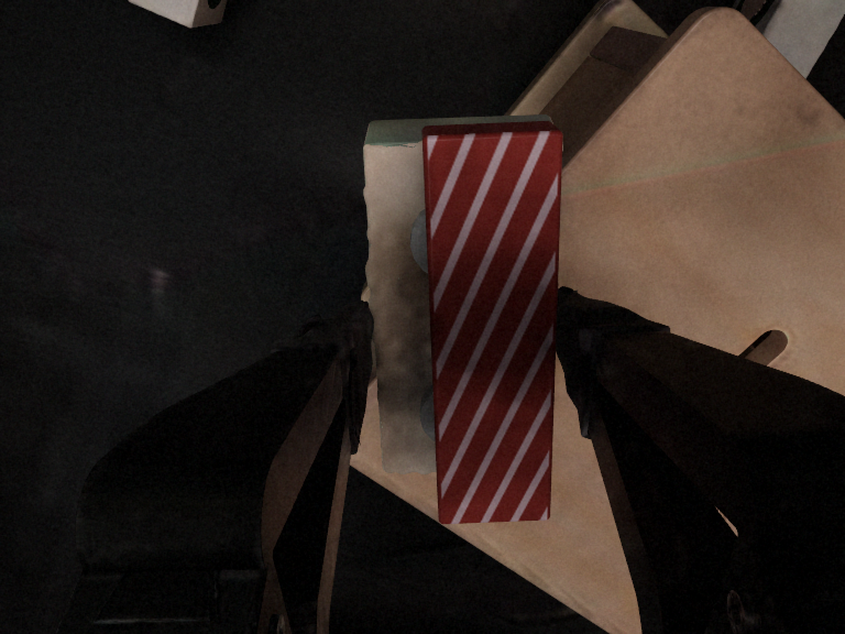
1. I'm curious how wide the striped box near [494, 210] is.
4 centimeters
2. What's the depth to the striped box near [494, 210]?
12 centimeters
